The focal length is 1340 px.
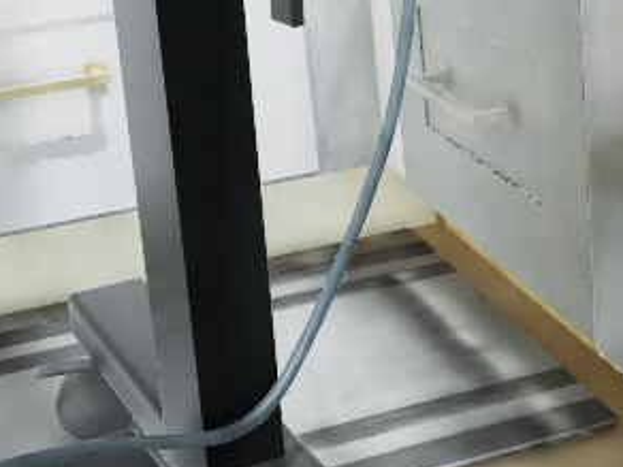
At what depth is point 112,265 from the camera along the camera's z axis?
4.720ft

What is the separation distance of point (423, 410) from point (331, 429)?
0.257 feet

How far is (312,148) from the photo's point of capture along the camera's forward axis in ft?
4.416

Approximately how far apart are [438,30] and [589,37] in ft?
0.944

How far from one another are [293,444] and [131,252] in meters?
0.632

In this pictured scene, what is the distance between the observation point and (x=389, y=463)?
1.047 m

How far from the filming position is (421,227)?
5.002 ft

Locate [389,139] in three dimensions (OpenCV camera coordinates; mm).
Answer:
(47, -56, 802)

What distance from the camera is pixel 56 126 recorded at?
1.270 meters

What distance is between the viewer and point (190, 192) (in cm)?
75.3

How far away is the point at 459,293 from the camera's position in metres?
1.328

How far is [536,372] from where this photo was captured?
1157 millimetres

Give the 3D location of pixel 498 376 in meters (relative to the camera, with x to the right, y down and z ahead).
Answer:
(0.162, 0.124, 1.158)

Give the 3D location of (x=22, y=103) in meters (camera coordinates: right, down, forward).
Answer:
(-0.266, -0.121, 1.254)

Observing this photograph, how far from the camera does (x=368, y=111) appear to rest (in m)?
1.370
